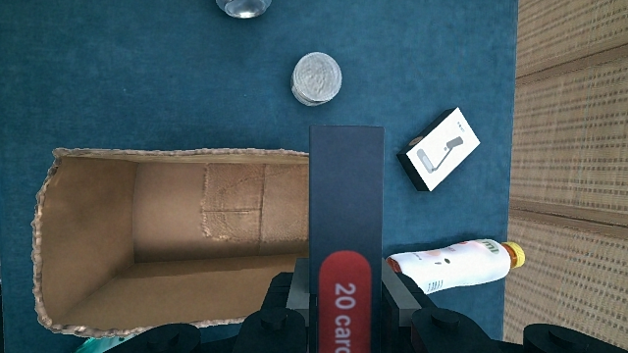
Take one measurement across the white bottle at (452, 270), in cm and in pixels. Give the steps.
Actual size ≈ 5.6 cm
Edge pixels: (448, 246), (456, 286)
Apparent size = √((456 - 448)² + (286 - 246)²) = 41 px
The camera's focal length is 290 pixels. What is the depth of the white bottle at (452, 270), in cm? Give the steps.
Distance = focal length · actual size / apparent size = 290 · 5.6 / 41 = 39.6 cm
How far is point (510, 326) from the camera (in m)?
0.879
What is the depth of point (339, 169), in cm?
6.7
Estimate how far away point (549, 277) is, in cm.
83.7
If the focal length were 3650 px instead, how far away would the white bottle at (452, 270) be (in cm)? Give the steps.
Distance = focal length · actual size / apparent size = 3650 · 5.6 / 41 = 498.5 cm
